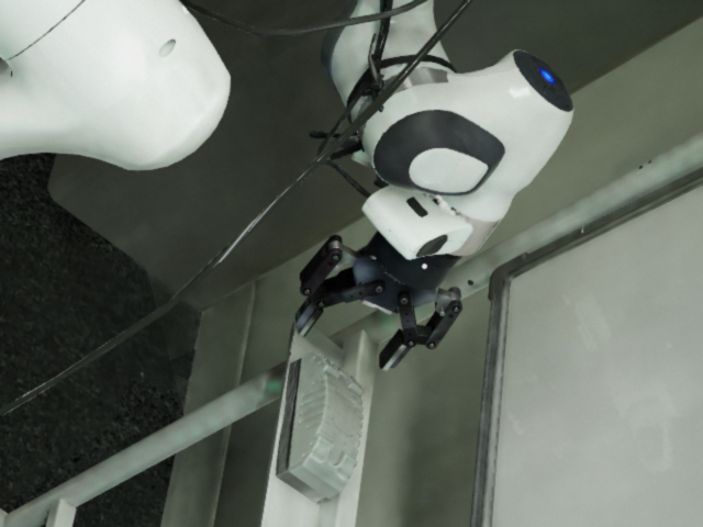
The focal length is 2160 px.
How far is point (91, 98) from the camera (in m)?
1.371
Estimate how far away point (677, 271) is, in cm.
184.3
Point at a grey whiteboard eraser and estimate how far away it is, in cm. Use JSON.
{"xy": [322, 393], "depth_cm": 202.7}
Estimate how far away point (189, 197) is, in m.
2.922
